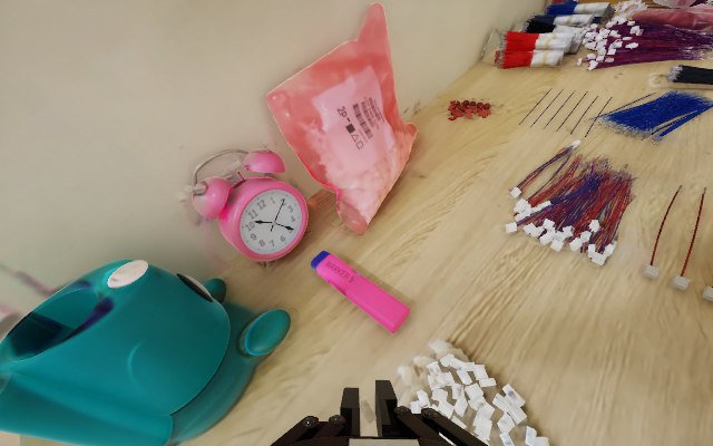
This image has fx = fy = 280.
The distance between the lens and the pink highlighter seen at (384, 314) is 231 millimetres.
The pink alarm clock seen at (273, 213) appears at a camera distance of 280 millimetres.
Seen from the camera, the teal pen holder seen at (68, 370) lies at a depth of 160 millimetres.
